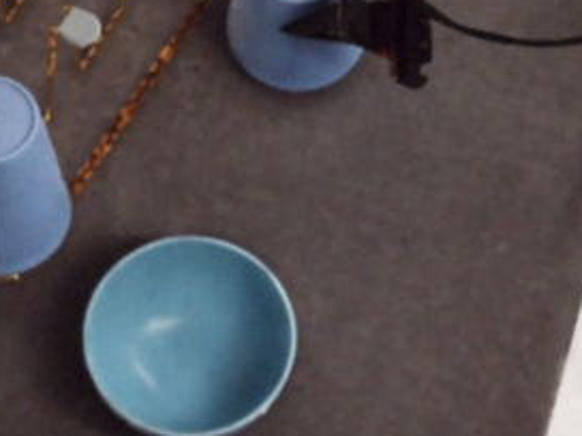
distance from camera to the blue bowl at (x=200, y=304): 2.55 m
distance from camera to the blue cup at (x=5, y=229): 2.47 m
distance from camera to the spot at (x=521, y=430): 2.54 m
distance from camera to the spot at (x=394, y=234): 2.58 m
